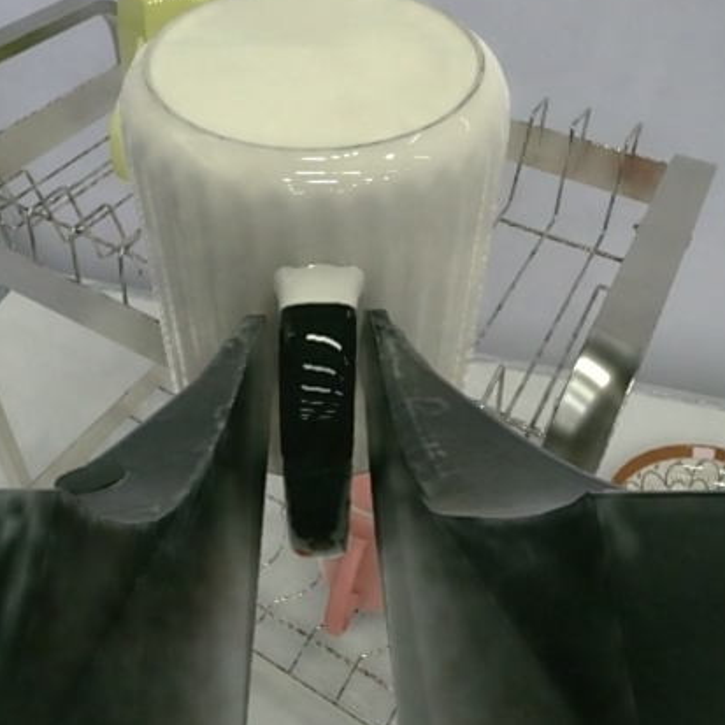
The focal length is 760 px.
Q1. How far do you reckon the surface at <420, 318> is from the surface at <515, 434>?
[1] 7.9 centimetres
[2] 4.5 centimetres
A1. [1] 7.9 centimetres

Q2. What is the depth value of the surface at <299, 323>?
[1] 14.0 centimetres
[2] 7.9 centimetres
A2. [1] 14.0 centimetres

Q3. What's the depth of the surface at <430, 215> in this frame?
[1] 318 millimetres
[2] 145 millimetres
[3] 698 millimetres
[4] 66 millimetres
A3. [2] 145 millimetres

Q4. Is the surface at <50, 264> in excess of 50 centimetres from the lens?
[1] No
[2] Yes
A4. [2] Yes

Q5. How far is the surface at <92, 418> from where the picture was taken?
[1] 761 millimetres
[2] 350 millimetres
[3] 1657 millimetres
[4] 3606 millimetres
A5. [1] 761 millimetres

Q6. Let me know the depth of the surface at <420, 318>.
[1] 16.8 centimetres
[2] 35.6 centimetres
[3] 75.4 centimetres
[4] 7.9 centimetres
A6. [1] 16.8 centimetres

